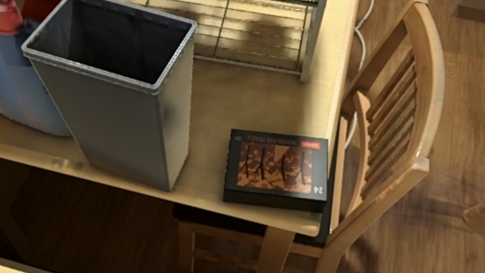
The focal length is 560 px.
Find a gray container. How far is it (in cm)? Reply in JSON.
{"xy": [99, 89], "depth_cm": 84.9}
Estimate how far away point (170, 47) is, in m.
0.913
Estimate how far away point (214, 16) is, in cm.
131.9
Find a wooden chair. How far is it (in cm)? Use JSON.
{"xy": [407, 129], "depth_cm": 117.2}
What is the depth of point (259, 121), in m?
1.194
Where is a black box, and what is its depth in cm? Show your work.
Location: (252, 180)
Edges: (226, 165), (327, 176)
Span in the image = sqrt((327 - 226)^2 + (176 - 165)^2) = 102 px
Real span: about 19.5 cm
Distance = focal length * real span / span in the image = 560 * 19.5 / 102 = 107.1 cm
